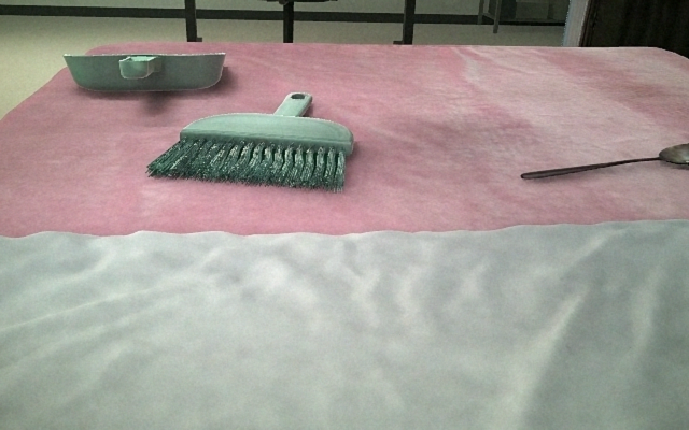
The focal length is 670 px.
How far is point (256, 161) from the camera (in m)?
0.425
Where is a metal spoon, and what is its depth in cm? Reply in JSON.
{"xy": [682, 153], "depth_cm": 48.0}
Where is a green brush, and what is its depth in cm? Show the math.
Pixel: (295, 153)
Edges: (180, 131), (352, 145)
Apparent size = sqrt((352 - 180)**2 + (145 - 131)**2) = 173 px
Real size ~ 11.9 cm
Depth = focal length * real size / apparent size = 670 * 11.9 / 173 = 46.1 cm
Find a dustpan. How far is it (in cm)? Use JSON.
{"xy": [124, 68], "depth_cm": 50.2}
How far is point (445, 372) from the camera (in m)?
0.242
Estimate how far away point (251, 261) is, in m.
0.306
